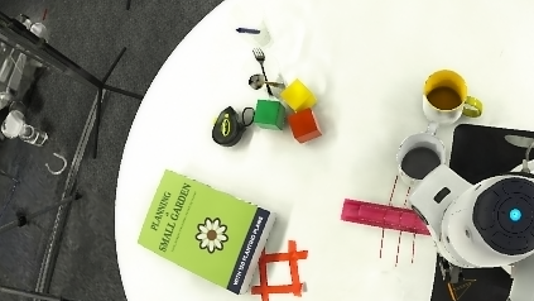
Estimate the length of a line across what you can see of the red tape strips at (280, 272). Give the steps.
True span ~ 8.3 cm
Opposite edges: (258, 269), (299, 275)
Apparent span = sqrt((299 - 258)**2 + (275 - 269)**2) = 41 px
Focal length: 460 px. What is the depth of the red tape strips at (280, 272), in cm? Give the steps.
Depth = focal length * true span / apparent span = 460 * 8.3 / 41 = 93.1 cm
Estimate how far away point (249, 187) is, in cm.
95.1
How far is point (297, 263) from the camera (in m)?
0.878
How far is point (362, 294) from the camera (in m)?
0.831
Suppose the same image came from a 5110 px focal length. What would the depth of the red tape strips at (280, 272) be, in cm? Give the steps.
Depth = focal length * true span / apparent span = 5110 * 8.3 / 41 = 1034.5 cm
